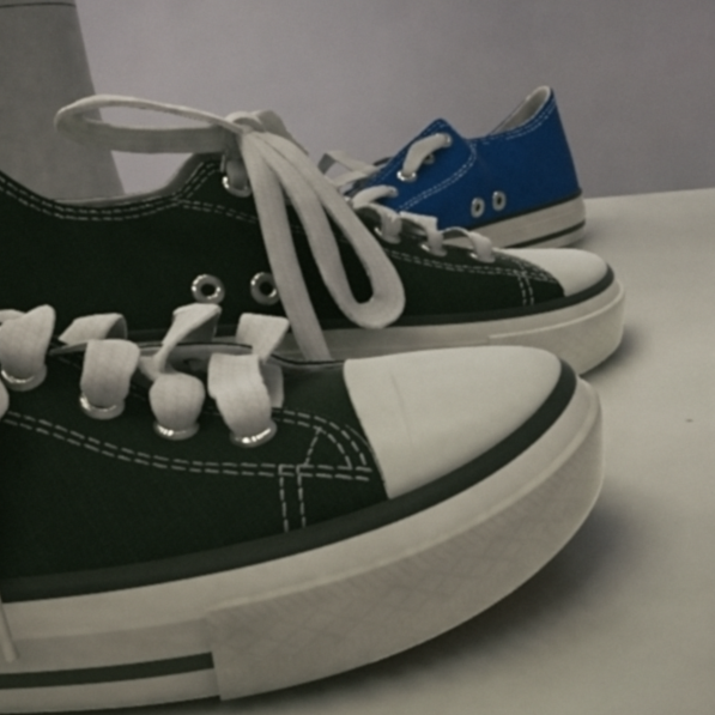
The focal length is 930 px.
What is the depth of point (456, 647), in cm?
17.4
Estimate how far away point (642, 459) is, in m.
0.238
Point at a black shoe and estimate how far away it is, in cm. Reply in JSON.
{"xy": [24, 552], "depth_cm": 16.9}
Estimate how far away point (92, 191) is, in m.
0.490
